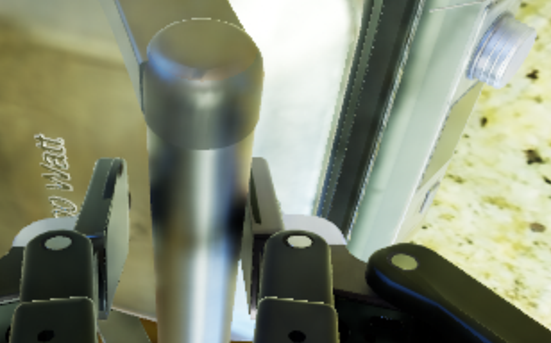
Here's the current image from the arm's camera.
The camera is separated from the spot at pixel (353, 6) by 21 centimetres.
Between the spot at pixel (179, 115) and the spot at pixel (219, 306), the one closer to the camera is the spot at pixel (179, 115).
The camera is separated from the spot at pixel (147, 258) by 31 centimetres.
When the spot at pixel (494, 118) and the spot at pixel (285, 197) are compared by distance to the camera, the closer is the spot at pixel (285, 197).
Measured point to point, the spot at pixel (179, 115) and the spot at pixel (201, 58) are 1 centimetre apart.
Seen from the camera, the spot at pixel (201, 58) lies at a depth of 10 centimetres.
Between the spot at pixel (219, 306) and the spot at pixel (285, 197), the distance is 13 centimetres.
